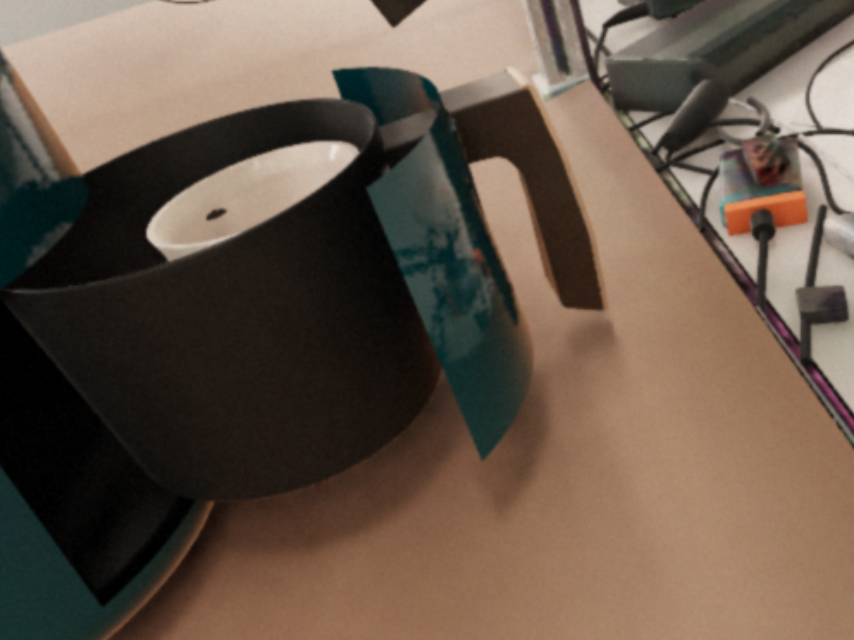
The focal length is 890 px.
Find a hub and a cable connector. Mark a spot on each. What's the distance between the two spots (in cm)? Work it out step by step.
Hub: pixel (777, 162), depth ≈ 52.9 cm
Cable connector: pixel (832, 303), depth ≈ 43.5 cm
Offset across the image ≈ 8.8 cm
Depth offset = 52.9 - 43.5 = 9.4 cm
Total distance = √(offset across the image² + depth offset²) = √(8.8² + 9.4²) = 12.9 cm
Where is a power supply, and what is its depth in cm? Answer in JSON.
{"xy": [787, 19], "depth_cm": 73.3}
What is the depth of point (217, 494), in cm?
36.2
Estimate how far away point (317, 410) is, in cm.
34.4
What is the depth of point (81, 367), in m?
0.33
